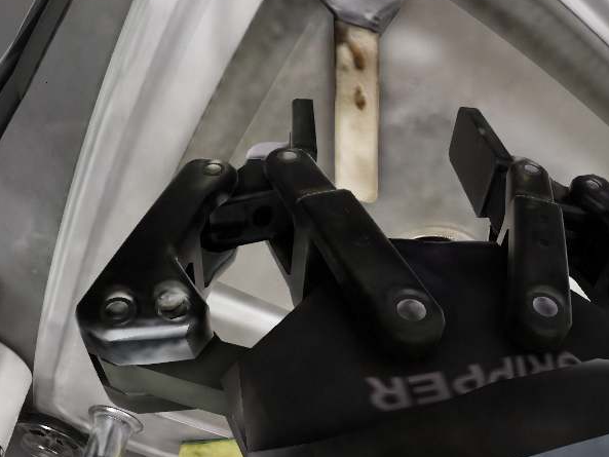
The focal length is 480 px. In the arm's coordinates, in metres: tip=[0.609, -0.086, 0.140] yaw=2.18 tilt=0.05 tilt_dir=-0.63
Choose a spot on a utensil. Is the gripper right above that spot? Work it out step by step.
Utensil: at (357, 41)
Where the gripper would land: (359, 22)
Gap right in the picture ≈ 0.000 m
Gap up in the picture ≈ -0.011 m
Picture right, in the arm's axes = (cos(yaw), sin(yaw)) = (cos(2.18), sin(2.18)) = (-0.572, 0.820)
Picture up, in the arm's axes = (-sin(yaw), cos(yaw)) = (-0.820, -0.572)
Move = gap right × picture right + gap up × picture up = 0.000 × (-0.572, 0.820) + (-0.011) × (-0.820, -0.572) = (0.009, 0.006) m
Goal = tip + move = (0.609, -0.086) + (0.009, 0.006) = (0.618, -0.080) m
Length of the move = √(0.009² + 0.006²) = 0.011 m
Lined up (within 0.02 m)? 0.011 < 0.02, so yes
